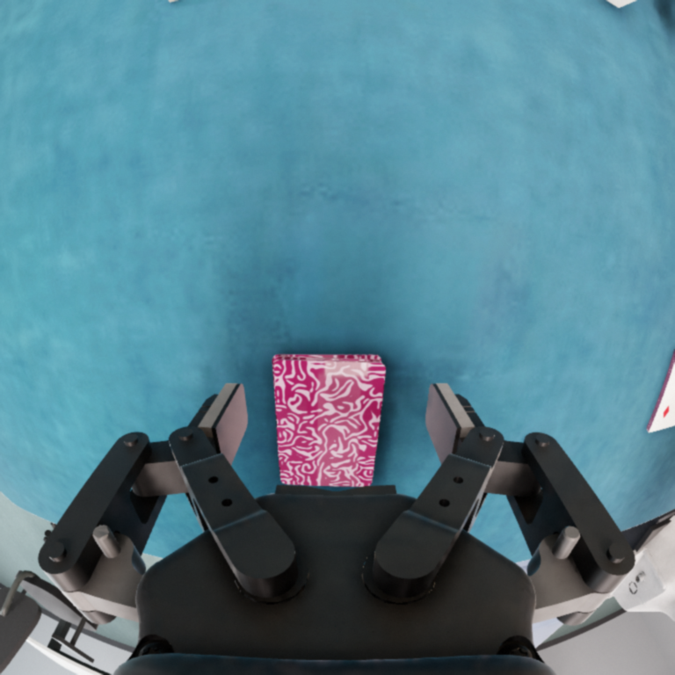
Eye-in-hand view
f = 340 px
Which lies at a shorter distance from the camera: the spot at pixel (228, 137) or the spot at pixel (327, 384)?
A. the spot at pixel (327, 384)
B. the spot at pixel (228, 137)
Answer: B. the spot at pixel (228, 137)
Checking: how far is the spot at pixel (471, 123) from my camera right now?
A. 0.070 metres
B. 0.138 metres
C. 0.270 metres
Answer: B. 0.138 metres
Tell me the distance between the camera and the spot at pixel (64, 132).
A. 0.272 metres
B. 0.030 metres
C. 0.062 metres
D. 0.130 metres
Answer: D. 0.130 metres
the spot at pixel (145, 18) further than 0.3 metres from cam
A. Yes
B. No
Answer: B. No
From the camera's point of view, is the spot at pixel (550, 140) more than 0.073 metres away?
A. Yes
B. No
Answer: A. Yes
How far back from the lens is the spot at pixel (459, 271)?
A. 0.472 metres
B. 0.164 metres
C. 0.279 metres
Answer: B. 0.164 metres
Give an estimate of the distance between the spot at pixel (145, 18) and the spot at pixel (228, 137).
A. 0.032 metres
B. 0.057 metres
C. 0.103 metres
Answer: C. 0.103 metres
